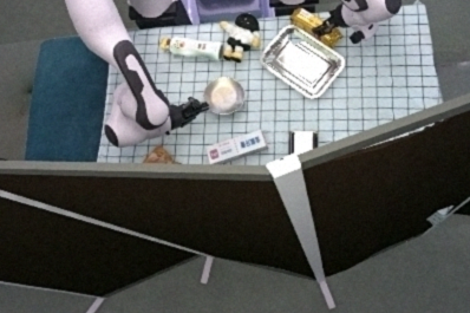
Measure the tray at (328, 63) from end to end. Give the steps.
Actual size ~ 24.8 cm
Edge pixels: (272, 40), (331, 81)
Size in pixels = sqrt((331 - 272)**2 + (81 - 40)**2) = 72 px
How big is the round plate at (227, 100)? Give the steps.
Actual size ~ 13.2 cm
Edge pixels: (203, 95), (244, 95)
Size in pixels = 244 - 203 = 41 px
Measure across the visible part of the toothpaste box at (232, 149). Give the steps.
Actual size ~ 18.3 cm
Edge pixels: (209, 157), (265, 139)
Size in pixels = sqrt((265 - 209)**2 + (157 - 139)**2) = 59 px
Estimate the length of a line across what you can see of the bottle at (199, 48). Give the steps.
Actual size ~ 20.0 cm
Edge pixels: (166, 43), (223, 52)
Size in pixels = sqrt((223 - 166)**2 + (52 - 43)**2) = 58 px
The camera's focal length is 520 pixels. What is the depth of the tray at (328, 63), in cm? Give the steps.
Depth = focal length * actual size / size in pixels = 520 * 24.8 / 72 = 179.1 cm
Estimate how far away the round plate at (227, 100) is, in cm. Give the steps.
Depth = focal length * actual size / size in pixels = 520 * 13.2 / 41 = 167.4 cm
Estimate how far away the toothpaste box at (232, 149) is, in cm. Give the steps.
Depth = focal length * actual size / size in pixels = 520 * 18.3 / 59 = 161.3 cm
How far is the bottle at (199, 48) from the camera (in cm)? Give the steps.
Depth = focal length * actual size / size in pixels = 520 * 20.0 / 58 = 179.3 cm
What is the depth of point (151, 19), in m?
1.871
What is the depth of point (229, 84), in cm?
169.9
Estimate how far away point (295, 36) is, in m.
1.764
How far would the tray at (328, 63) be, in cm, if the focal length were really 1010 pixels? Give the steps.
Depth = focal length * actual size / size in pixels = 1010 * 24.8 / 72 = 347.9 cm
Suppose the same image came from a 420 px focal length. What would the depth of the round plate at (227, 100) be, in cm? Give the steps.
Depth = focal length * actual size / size in pixels = 420 * 13.2 / 41 = 135.2 cm
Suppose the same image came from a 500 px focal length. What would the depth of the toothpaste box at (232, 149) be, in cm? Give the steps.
Depth = focal length * actual size / size in pixels = 500 * 18.3 / 59 = 155.1 cm
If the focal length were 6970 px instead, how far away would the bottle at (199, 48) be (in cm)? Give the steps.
Depth = focal length * actual size / size in pixels = 6970 * 20.0 / 58 = 2403.4 cm
